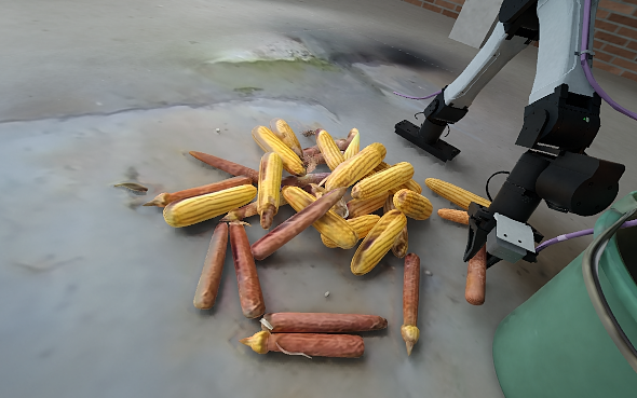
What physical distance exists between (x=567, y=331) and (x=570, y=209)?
0.15m

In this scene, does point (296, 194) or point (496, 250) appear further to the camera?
point (296, 194)

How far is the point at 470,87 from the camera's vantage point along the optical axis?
0.63 m

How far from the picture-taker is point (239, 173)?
580mm

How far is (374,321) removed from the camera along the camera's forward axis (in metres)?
0.40

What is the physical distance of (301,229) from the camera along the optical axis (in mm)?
444

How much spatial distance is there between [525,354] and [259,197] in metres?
0.46

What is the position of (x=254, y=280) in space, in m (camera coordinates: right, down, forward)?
(-0.099, 0.126, 0.404)

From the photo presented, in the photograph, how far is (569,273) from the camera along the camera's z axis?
33.6 cm

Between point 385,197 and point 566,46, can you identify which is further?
point 385,197

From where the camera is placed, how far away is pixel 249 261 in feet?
1.40

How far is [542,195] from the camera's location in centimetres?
38.4

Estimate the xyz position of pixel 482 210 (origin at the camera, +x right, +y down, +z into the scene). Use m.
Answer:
(0.268, 0.020, 0.440)

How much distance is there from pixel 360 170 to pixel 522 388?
1.394 ft

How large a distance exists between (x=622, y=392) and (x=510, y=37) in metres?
0.56

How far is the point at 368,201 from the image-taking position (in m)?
0.56

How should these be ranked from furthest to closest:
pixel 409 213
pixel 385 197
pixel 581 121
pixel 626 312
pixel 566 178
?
pixel 385 197 > pixel 409 213 > pixel 581 121 > pixel 566 178 > pixel 626 312
